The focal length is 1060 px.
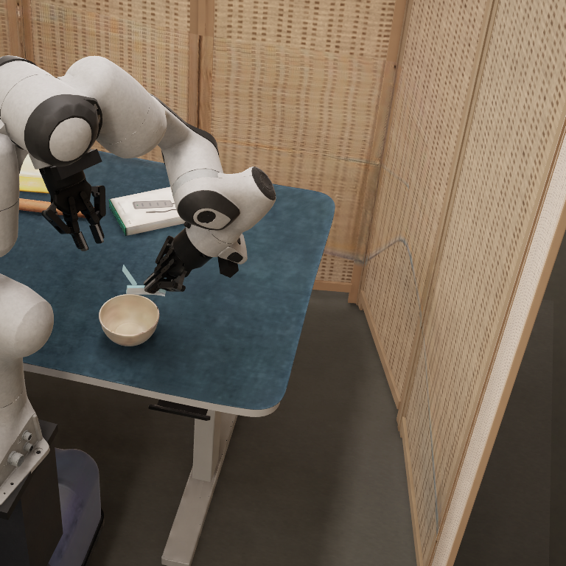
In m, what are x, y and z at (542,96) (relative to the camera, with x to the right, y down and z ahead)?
(0.431, -0.310, 1.766)

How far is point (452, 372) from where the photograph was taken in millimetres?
2321

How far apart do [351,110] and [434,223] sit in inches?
18.72

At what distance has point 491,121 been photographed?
2089mm

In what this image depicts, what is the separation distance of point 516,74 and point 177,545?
4.525 ft

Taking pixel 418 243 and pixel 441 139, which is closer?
pixel 441 139

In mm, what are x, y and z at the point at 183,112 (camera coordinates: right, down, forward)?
(-270, -461, 2877)

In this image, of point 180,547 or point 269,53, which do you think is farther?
point 269,53

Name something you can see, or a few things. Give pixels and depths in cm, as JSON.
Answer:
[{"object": "beige bowl", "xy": [132, 314], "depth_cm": 214.1}]

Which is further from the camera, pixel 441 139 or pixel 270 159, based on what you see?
pixel 270 159

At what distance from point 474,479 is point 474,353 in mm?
698

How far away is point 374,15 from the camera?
8.730 ft

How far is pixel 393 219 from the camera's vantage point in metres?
2.879

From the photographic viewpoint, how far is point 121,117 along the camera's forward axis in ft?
5.211

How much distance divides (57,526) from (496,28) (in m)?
1.307

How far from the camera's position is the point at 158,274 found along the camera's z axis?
6.695 feet

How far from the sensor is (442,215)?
8.128ft

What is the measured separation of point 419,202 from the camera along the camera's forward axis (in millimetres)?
2647
